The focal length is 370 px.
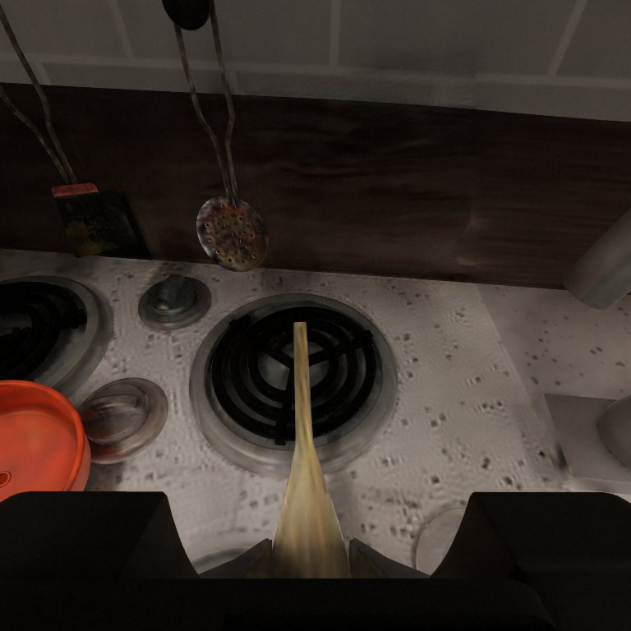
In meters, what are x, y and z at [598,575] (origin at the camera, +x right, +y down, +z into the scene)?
(0.028, 0.026, 0.037)

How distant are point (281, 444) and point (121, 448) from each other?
9.0 cm

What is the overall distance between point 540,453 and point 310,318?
0.160 meters

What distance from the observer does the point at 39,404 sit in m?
0.213

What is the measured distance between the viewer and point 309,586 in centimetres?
3.4

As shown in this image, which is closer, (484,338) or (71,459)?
(71,459)

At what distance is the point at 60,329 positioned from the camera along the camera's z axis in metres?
0.256

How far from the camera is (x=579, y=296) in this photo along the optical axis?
0.430ft

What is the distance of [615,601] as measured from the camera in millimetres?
38

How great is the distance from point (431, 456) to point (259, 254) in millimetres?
156

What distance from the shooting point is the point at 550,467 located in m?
0.211

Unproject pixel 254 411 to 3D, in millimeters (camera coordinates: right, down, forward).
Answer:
(-36, 56, 217)

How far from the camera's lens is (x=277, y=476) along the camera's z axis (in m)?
0.203

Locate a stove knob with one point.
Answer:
[122,400]

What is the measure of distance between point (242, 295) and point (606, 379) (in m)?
0.264

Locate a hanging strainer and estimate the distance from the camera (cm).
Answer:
(259,258), 22.8 cm

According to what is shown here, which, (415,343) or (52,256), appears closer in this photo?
(415,343)

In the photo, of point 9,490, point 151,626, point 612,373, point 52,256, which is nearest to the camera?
point 151,626

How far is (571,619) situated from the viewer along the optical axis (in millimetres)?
39
